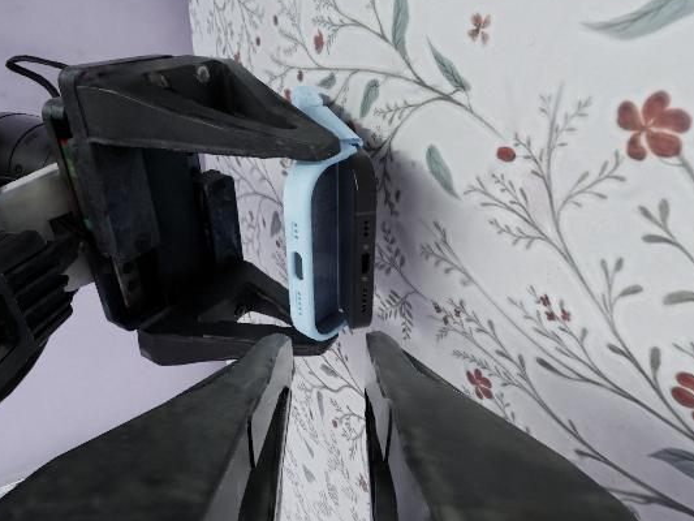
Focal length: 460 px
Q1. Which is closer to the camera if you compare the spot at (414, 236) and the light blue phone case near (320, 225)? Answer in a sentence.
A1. From the camera's viewpoint, the closer of the spot at (414, 236) and the light blue phone case near (320, 225) is the light blue phone case near (320, 225).

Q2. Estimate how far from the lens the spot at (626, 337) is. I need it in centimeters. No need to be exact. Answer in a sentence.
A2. From the lens, the spot at (626, 337) is about 14 centimeters away.

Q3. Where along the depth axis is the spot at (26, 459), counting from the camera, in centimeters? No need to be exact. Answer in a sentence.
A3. The spot at (26, 459) lies at roughly 67 centimeters from the camera.

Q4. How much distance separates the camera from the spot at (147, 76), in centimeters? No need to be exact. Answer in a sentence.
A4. The distance between the lens and the spot at (147, 76) is 15 centimeters.

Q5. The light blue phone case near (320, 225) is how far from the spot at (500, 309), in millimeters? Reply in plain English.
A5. Straight-line distance, the spot at (500, 309) to the light blue phone case near (320, 225): 78 millimeters.

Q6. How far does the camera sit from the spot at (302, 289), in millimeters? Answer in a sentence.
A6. The spot at (302, 289) has a depth from the camera of 164 millimeters.

